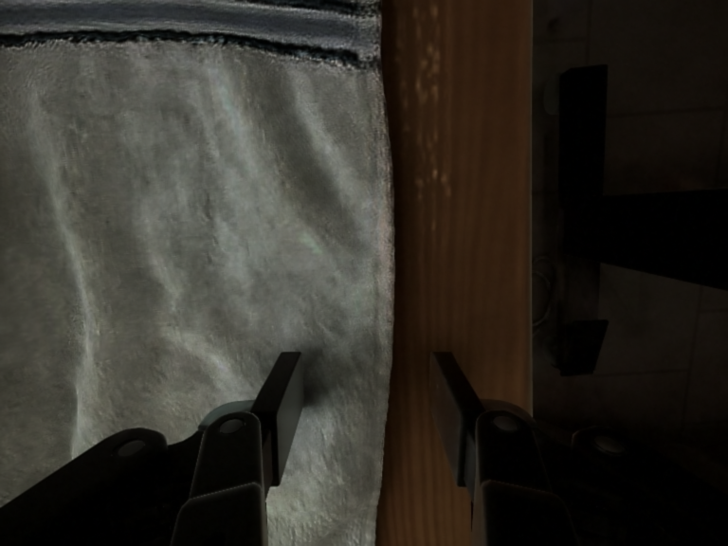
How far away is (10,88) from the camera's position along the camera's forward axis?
0.103 metres

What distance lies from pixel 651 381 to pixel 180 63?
43.43 inches

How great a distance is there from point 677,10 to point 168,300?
1031 millimetres

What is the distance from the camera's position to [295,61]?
102 mm

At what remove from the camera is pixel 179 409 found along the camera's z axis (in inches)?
4.91

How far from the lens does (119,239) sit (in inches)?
4.32

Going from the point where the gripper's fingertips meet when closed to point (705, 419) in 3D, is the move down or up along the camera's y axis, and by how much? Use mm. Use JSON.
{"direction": "down", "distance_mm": 337}

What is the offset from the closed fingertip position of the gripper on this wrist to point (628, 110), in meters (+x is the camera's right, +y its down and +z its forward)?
(0.560, -0.381, 0.570)

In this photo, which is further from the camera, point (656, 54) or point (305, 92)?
point (656, 54)

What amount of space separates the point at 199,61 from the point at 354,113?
0.051 meters

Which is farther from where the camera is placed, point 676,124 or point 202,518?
point 676,124

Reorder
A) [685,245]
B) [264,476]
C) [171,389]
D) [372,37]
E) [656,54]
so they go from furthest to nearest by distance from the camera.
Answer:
[656,54]
[685,245]
[171,389]
[372,37]
[264,476]

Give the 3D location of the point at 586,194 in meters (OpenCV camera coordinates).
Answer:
(0.425, -0.149, 0.622)

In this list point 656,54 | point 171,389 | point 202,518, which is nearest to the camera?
point 202,518

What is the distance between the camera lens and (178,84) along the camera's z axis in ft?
0.340

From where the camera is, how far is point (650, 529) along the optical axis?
65 millimetres

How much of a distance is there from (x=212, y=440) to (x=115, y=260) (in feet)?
0.257

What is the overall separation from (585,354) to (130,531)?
764 mm

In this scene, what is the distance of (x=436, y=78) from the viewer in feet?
0.352

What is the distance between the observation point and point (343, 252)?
4.37 inches

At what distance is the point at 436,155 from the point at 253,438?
0.099 m

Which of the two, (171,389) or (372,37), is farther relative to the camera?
(171,389)

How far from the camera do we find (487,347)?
0.126 m

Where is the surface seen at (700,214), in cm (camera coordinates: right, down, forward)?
(38.4, -6.7, 37.2)

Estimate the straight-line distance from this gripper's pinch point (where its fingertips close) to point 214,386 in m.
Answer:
0.058

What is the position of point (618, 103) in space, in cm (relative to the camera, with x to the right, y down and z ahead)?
(53.7, -35.7, 68.7)

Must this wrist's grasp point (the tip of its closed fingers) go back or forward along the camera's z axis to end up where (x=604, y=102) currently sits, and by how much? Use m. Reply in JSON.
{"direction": "forward", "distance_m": 0.472}
